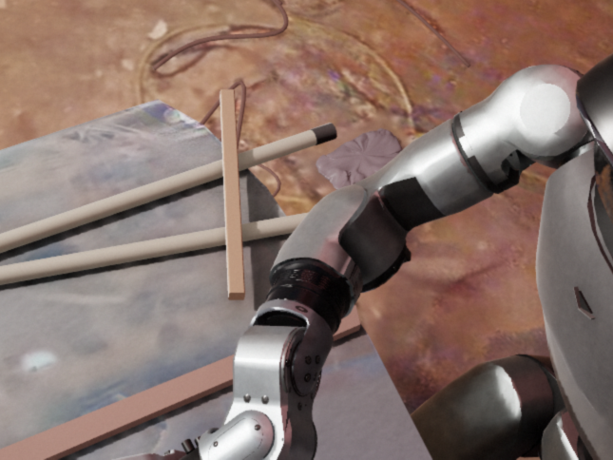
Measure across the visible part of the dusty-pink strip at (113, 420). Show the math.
Physical span ≈ 2.4 cm
Edge pixels: (107, 406), (118, 433)
Span in pixels = √((118 − 107)² + (433 − 406)²) = 29 px
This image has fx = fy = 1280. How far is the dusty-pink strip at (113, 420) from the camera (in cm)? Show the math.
Distance = focal length × physical span / span in pixels = 1280 × 2.4 / 29 = 105.9 cm
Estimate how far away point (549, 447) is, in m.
1.151
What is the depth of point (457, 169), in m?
0.938
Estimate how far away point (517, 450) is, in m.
1.215
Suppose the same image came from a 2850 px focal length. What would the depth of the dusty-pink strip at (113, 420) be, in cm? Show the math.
Distance = focal length × physical span / span in pixels = 2850 × 2.4 / 29 = 235.9 cm
